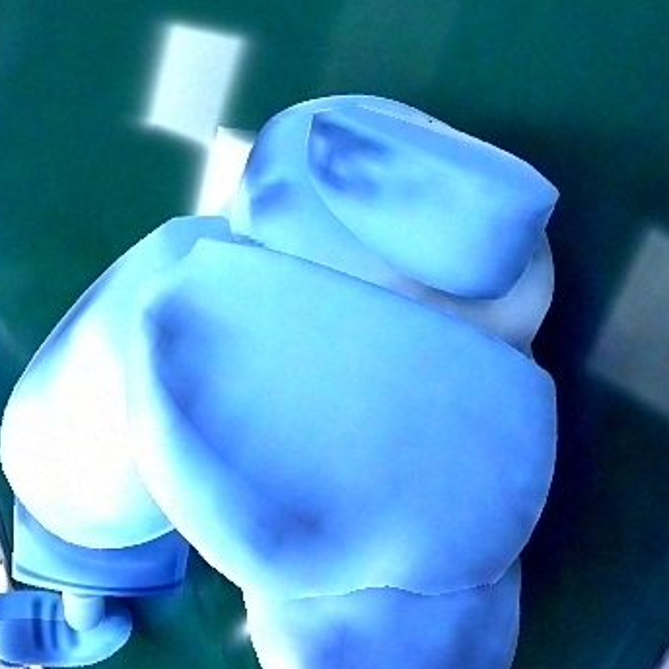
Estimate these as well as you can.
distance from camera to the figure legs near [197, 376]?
8.5 cm.
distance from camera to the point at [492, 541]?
8.5 cm.
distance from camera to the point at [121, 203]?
21.0 cm.
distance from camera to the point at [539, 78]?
11.6 cm.
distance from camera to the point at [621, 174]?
11.0 cm.
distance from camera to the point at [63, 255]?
24.4 cm.
